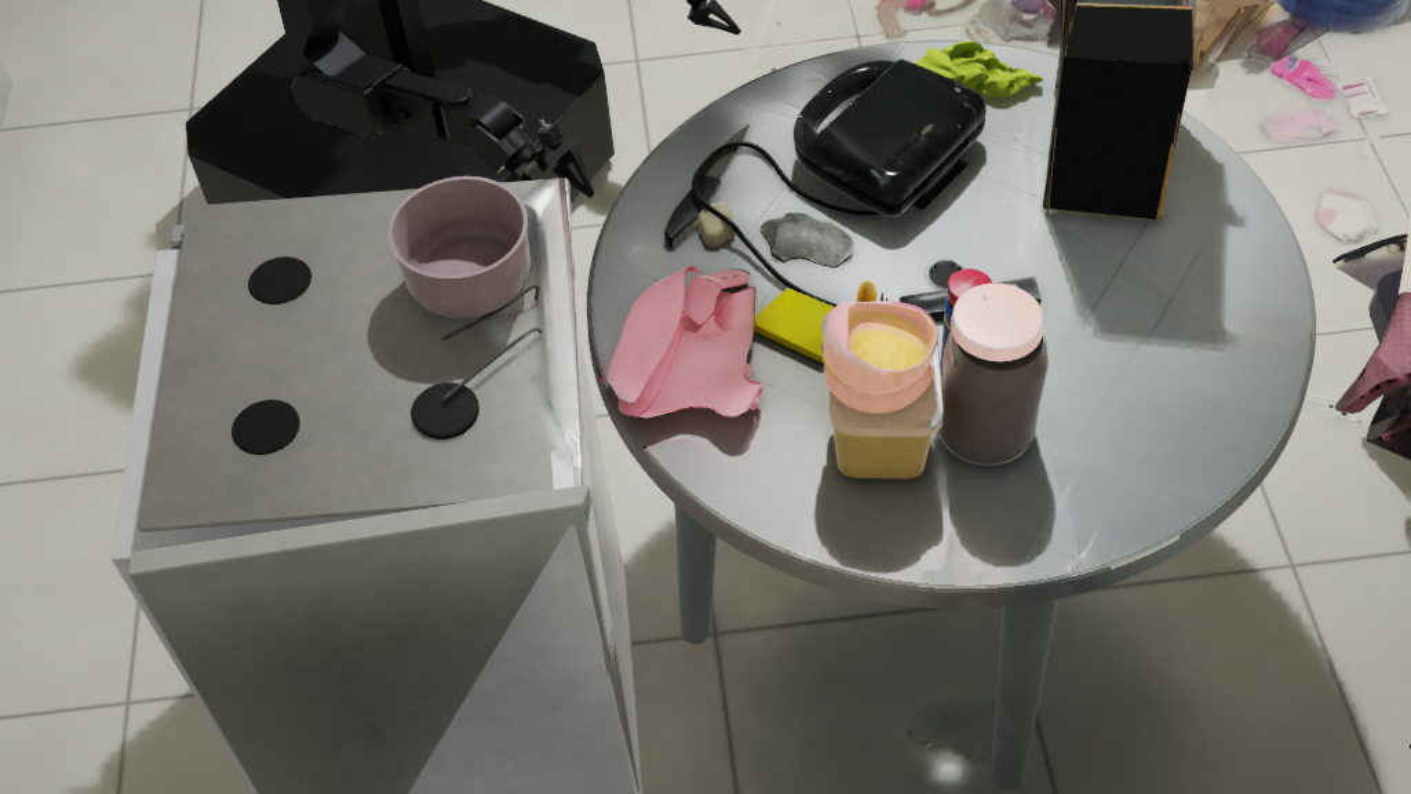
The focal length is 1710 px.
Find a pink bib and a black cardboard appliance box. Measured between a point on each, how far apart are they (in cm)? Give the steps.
Pink bib: at (656, 342), depth: about 208.5 cm
Black cardboard appliance box: at (1114, 168), depth: about 217.4 cm
Offset across the image: about 62.0 cm
Depth offset = 217.4 - 208.5 = 8.9 cm
Distance = sqrt(offset across the image^2 + depth offset^2) = sqrt(62.0^2 + 8.9^2) = 62.6 cm
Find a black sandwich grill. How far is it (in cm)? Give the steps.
Pixel: (934, 121)
Edges: (814, 95), (963, 170)
Apparent size = sqrt((963 - 814)^2 + (170 - 95)^2) = 167 px
Real size: about 22.5 cm
Distance from the camera = focal length * real size / apparent size = 1710 * 22.5 / 167 = 230.4 cm
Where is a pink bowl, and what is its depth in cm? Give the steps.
Pixel: (899, 346)
Edges: (879, 302), (879, 413)
Apparent size = 413 - 302 = 111 px
Real size: about 13.0 cm
Distance from the camera = focal length * real size / apparent size = 1710 * 13.0 / 111 = 200.3 cm
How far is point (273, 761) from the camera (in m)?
2.18
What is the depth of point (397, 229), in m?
1.97
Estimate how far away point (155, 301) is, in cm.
206.9
